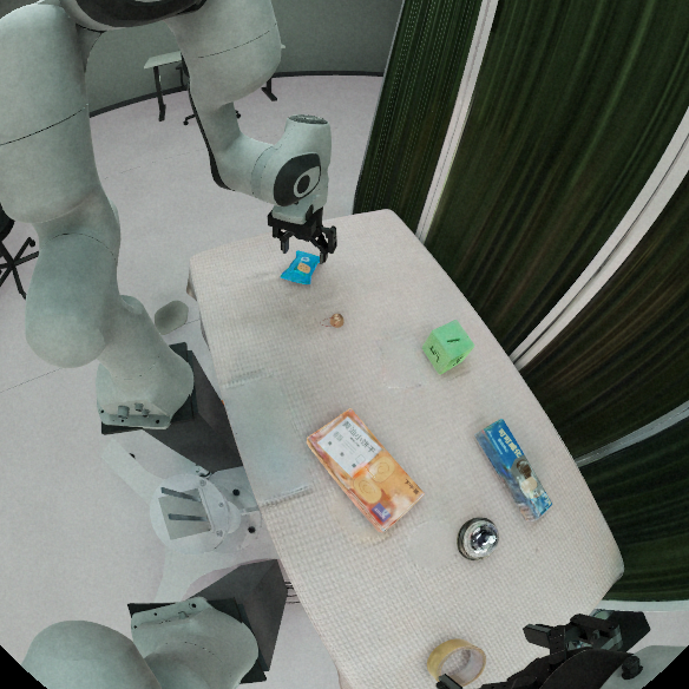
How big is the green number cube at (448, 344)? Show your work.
Real size ≈ 9.8 cm
Endpoints: (428, 358), (467, 332)
Apparent size = √((467 − 428)² + (358 − 332)²) = 47 px
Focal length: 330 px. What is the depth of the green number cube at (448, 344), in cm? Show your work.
Distance from the camera = focal length × real size / apparent size = 330 × 9.8 / 47 = 68.8 cm
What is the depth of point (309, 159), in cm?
47.4
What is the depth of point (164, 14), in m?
0.136
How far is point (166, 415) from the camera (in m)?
0.526
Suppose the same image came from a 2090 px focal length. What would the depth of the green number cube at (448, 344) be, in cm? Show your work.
Distance from the camera = focal length × real size / apparent size = 2090 × 9.8 / 47 = 435.8 cm
